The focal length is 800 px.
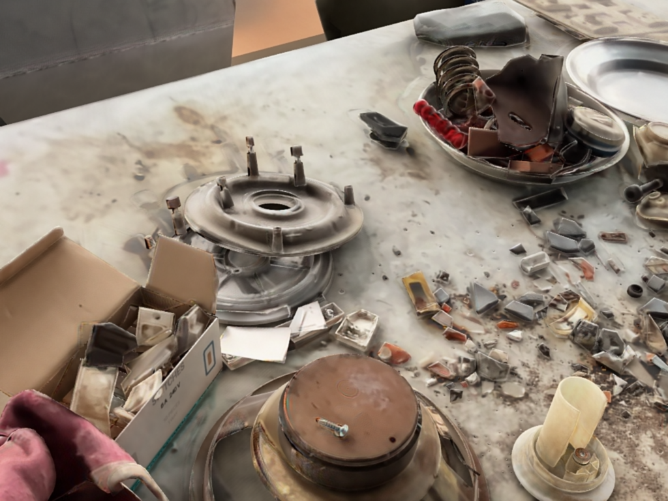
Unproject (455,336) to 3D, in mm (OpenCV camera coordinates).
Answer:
(102, 73, 674)

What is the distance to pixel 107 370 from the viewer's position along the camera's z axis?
544 millimetres

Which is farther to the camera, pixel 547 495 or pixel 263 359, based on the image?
pixel 263 359

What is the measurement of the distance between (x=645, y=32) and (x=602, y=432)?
30.18 inches

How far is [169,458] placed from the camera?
564mm

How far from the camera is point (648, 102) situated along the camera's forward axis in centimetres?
102.8

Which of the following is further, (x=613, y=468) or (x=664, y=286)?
(x=664, y=286)

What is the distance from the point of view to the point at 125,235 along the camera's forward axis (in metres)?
0.749

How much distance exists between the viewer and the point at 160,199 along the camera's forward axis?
2.613ft

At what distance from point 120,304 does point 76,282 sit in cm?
3.7

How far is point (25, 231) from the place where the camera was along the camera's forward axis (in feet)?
2.438

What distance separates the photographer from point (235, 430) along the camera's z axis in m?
0.538

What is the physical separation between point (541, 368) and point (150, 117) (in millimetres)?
521

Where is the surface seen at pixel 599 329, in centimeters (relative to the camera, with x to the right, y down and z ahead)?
(23.1, 6.9, 69.9)

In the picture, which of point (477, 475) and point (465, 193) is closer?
point (477, 475)

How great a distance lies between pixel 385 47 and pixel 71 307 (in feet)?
2.186

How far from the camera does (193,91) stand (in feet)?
3.179
